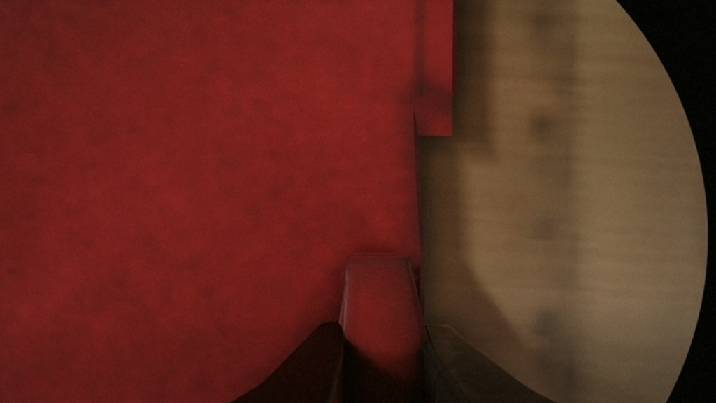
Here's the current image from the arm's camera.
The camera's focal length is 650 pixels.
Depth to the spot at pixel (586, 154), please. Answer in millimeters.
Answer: The camera is 121 millimeters from the spot at pixel (586, 154).
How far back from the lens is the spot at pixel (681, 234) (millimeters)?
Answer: Depth: 120 millimeters.
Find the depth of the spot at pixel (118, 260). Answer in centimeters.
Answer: It's 10.9 centimeters away.
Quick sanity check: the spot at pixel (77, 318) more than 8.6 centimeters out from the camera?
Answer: Yes
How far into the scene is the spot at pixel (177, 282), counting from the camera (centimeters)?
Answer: Its depth is about 10.8 centimeters.
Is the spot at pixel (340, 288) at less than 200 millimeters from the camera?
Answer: Yes
